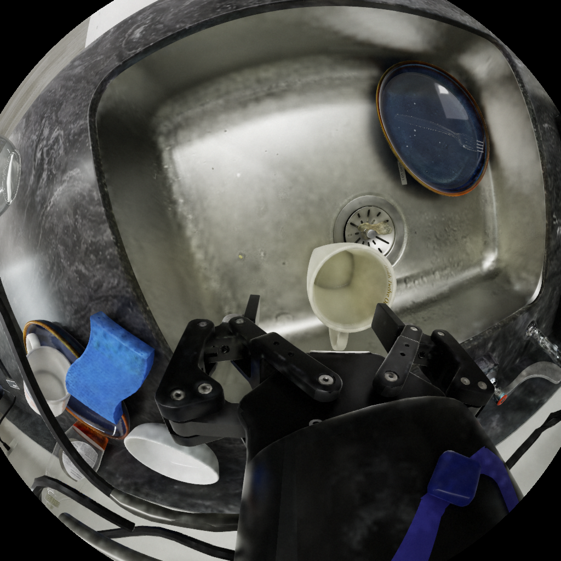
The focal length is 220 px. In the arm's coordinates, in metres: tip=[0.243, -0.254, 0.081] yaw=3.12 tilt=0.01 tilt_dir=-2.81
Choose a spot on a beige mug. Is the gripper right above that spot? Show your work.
Beige mug: at (331, 274)
Going straight down, the gripper lands at: (311, 285)
Error right in the image ~ 0.020 m
Error up in the image ~ 0.010 m
Image right, in the arm's axes = (cos(yaw), sin(yaw)) = (cos(3.12), sin(3.12)) = (-1.000, 0.022)
Image up, in the arm's axes = (-sin(yaw), cos(yaw)) = (-0.022, -1.000)
Move = error right * image right + error up * image up = 0.020 * (-1.000, 0.022) + 0.010 * (-0.022, -1.000) = (-0.020, -0.010) m
Target = tip + move = (0.243, -0.254) + (-0.020, -0.010) = (0.223, -0.264) m
Length of the move = sqrt((-0.020)**2 + (-0.010)**2) = 0.022 m
Lined up (within 0.02 m)? 0.022 >= 0.02, so no
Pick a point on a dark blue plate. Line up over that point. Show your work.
Dark blue plate: at (446, 109)
Going straight down, the gripper lands at: (311, 285)
Error right in the image ~ 0.209 m
Error up in the image ~ 0.272 m
Image right, in the arm's axes = (cos(yaw), sin(yaw)) = (cos(3.12), sin(3.12)) = (-1.000, 0.022)
Image up, in the arm's axes = (-sin(yaw), cos(yaw)) = (-0.022, -1.000)
Move = error right * image right + error up * image up = 0.209 * (-1.000, 0.022) + 0.272 * (-0.022, -1.000) = (-0.215, -0.267) m
Target = tip + move = (0.243, -0.254) + (-0.215, -0.267) = (0.028, -0.521) m
Length of the move = sqrt((-0.215)**2 + (-0.267)**2) = 0.343 m
Lined up before the move (within 0.02 m)? 0.343 >= 0.02, so no
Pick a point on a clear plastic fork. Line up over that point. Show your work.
Clear plastic fork: at (438, 127)
Going straight down, the gripper lands at: (311, 285)
Error right in the image ~ 0.183 m
Error up in the image ~ 0.225 m
Image right, in the arm's axes = (cos(yaw), sin(yaw)) = (cos(3.12), sin(3.12)) = (-1.000, 0.022)
Image up, in the arm's axes = (-sin(yaw), cos(yaw)) = (-0.022, -1.000)
Move = error right * image right + error up * image up = 0.183 * (-1.000, 0.022) + 0.225 * (-0.022, -1.000) = (-0.188, -0.221) m
Target = tip + move = (0.243, -0.254) + (-0.188, -0.221) = (0.055, -0.475) m
Length of the move = sqrt((-0.188)**2 + (-0.221)**2) = 0.290 m
Lined up before the move (within 0.02 m)? 0.290 >= 0.02, so no
